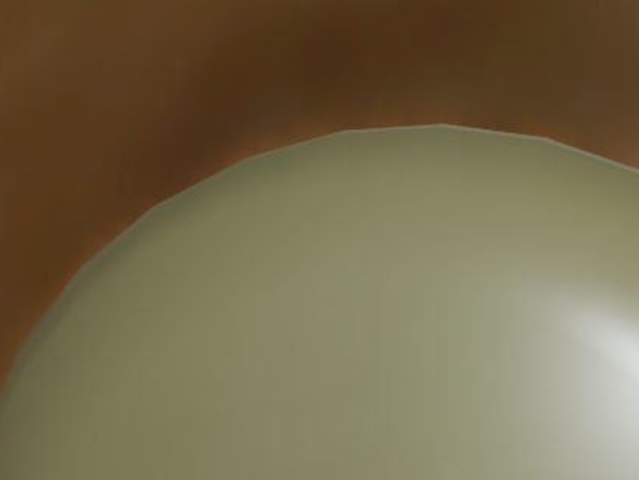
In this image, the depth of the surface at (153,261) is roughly 292 mm.
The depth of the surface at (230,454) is 284 mm.
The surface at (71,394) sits 294 mm from the camera.
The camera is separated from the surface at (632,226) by 279 mm.
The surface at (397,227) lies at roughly 282 mm from the camera.
